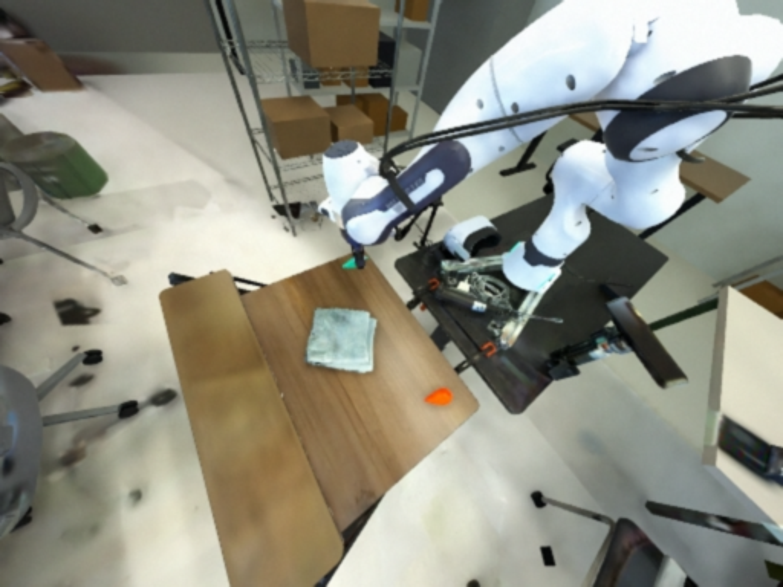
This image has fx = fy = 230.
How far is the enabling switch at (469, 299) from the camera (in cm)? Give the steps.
Physical size ≈ 25.4 cm
Endpoints: (437, 290), (518, 314)
Size in pixels = √((518 − 437)² + (314 − 290)²) = 84 px
Distance from the camera = focal length × physical size / size in pixels = 230 × 25.4 / 84 = 69.5 cm
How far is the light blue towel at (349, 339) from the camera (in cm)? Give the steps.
Physical size ≈ 17.4 cm
Endpoints: (310, 334), (372, 343)
Size in pixels = √((372 − 310)² + (343 − 334)²) = 63 px
Distance from the camera = focal length × physical size / size in pixels = 230 × 17.4 / 63 = 63.5 cm
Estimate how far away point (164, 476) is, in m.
0.974
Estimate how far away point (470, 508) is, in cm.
106.6
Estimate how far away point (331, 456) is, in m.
0.523
